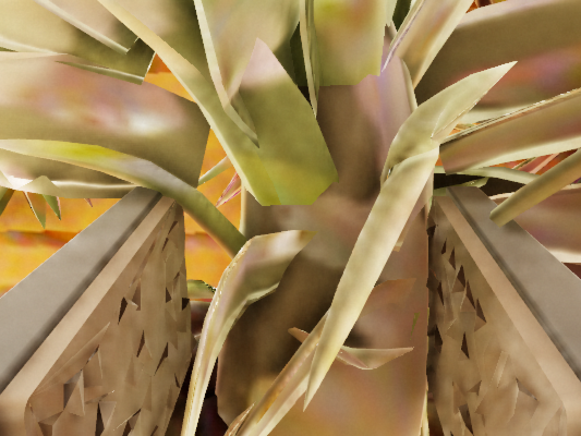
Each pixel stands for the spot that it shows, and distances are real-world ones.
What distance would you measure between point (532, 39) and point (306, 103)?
37 mm

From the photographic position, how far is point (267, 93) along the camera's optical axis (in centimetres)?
6.1

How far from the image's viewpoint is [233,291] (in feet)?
0.220

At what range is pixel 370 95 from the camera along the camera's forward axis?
0.219 feet

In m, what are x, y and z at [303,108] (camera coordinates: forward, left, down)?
(0.062, -0.001, -0.011)

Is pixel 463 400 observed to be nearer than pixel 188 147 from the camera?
Yes

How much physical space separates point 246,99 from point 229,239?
0.021 m

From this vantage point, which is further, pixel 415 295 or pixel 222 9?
pixel 415 295

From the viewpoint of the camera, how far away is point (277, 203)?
0.232ft

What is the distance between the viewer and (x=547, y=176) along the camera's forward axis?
0.199ft

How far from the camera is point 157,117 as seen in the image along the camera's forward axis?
8.4 centimetres

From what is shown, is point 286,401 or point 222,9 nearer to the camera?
point 222,9

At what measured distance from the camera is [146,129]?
0.085 m

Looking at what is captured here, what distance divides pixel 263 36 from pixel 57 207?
134mm

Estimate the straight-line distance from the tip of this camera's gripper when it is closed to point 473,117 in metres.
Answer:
0.035

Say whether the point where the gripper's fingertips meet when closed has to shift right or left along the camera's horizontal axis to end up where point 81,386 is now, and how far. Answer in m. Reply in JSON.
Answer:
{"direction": "left", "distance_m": 0.017}

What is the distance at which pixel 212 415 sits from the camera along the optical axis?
7.8cm

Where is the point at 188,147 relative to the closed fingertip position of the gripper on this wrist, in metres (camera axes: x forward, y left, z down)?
(0.004, 0.017, -0.018)

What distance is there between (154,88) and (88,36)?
0.010 meters

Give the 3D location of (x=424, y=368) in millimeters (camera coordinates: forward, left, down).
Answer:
(76, -17, 19)

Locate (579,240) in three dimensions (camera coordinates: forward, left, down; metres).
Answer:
(0.080, -0.039, 0.003)

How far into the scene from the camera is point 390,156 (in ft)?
0.191

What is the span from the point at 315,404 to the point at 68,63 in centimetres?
5.3

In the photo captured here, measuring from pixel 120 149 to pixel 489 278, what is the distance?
0.056 m
